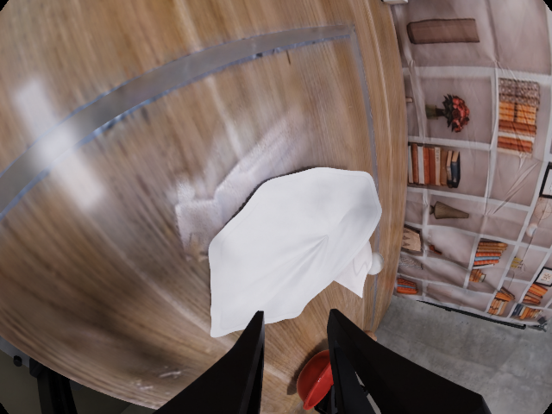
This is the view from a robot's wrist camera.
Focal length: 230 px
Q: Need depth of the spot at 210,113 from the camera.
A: 0.142 m
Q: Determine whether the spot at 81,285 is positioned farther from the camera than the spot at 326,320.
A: nope
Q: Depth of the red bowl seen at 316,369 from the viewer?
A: 0.349 m
